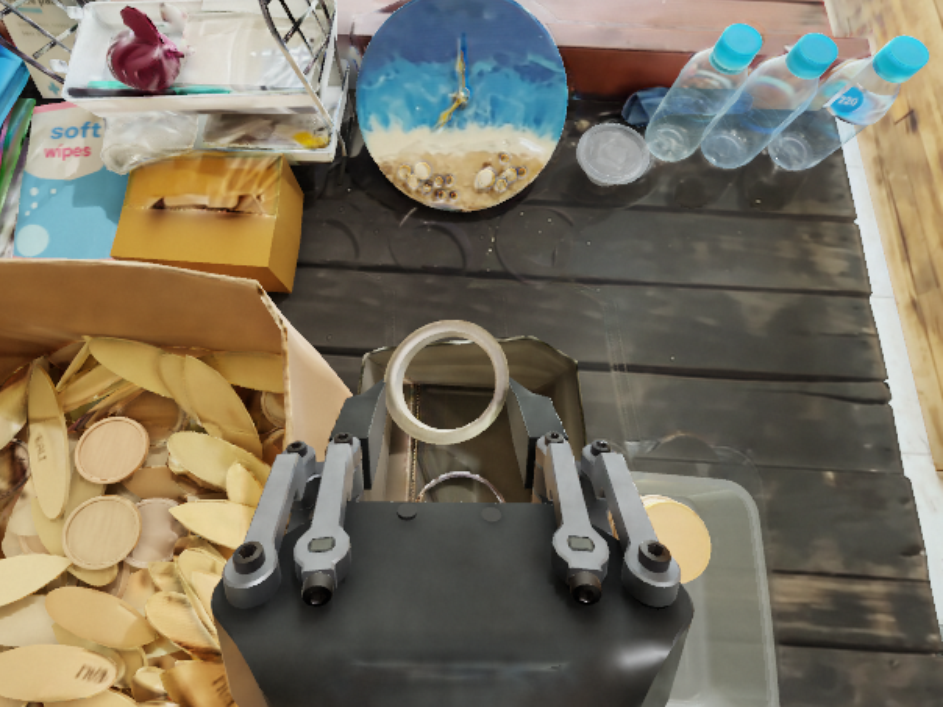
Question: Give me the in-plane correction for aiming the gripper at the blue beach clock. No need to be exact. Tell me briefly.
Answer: 0.02 m to the right and 0.14 m up, roughly.

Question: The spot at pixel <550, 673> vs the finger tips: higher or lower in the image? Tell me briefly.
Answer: In the image, the spot at pixel <550, 673> appears lower than the finger tips.

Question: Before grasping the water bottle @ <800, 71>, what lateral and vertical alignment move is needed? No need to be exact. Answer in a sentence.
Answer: Correction is 0.29 m to the right and 0.16 m up.

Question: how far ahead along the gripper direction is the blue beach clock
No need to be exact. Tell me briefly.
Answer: 0.29 m forward.

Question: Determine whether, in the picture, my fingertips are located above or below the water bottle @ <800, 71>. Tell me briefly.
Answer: The fingertips appear below the water bottle @ <800, 71> in the picture.

